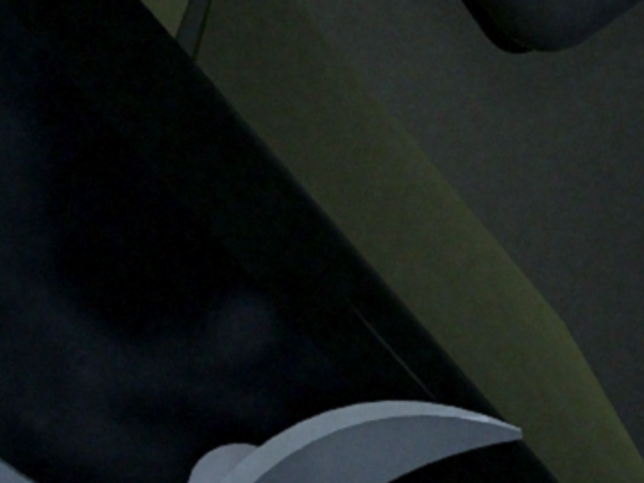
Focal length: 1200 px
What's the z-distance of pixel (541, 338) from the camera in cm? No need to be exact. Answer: 72
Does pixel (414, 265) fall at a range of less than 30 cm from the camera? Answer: no
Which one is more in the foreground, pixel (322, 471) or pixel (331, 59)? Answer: pixel (322, 471)
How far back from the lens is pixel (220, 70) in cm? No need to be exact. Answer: 41
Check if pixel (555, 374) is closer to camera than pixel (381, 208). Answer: no
